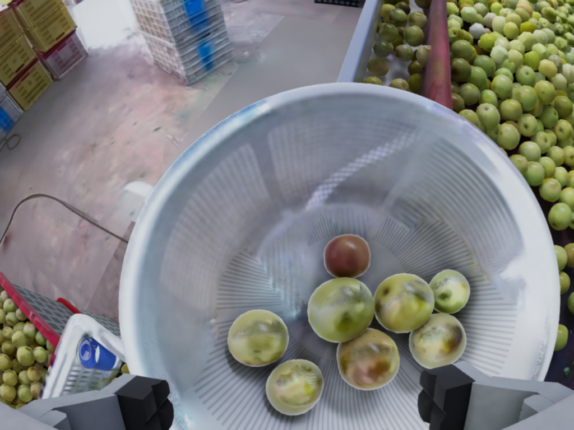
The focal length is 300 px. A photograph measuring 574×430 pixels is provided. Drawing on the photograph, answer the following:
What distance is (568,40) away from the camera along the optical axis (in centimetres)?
34.6

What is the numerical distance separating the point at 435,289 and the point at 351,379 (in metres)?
0.087

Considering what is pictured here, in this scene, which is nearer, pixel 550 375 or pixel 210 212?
pixel 210 212

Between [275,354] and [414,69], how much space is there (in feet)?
1.356

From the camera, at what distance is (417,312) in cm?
17.2

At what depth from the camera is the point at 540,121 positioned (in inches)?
12.40

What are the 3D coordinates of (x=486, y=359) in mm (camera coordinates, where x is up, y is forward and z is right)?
(-99, 154, 136)

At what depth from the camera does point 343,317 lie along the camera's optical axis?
0.172 metres

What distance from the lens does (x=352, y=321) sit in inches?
6.73

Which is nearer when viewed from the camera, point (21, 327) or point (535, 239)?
point (535, 239)

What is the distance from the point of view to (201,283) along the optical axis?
185mm

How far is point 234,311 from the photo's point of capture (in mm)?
207

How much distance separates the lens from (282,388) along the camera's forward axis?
0.157m

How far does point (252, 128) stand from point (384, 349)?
154mm

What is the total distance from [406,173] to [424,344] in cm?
12.3

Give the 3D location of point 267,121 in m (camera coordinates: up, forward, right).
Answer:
(0.054, 0.164, -0.011)

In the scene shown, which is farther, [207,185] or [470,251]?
[470,251]
